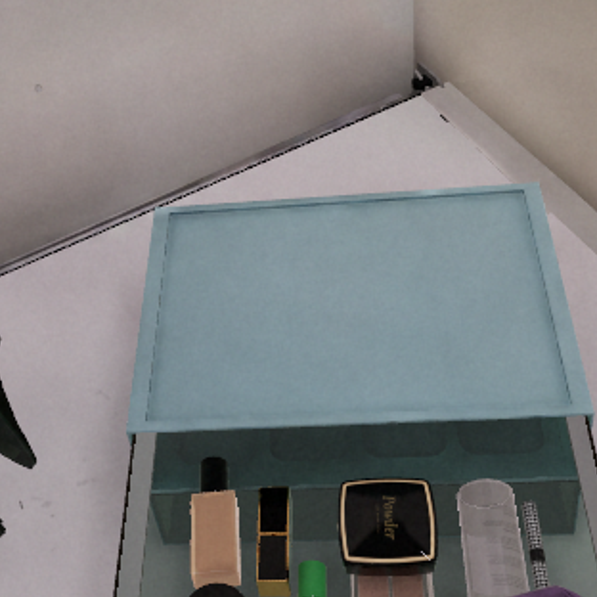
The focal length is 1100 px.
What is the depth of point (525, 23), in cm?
109.2
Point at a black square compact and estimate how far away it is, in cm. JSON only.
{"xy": [391, 515], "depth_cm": 75.9}
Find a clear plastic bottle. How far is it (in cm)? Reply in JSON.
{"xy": [479, 536], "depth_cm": 73.9}
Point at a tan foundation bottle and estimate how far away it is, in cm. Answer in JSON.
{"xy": [209, 546], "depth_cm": 77.6}
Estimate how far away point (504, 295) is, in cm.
84.2
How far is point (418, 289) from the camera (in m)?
0.86
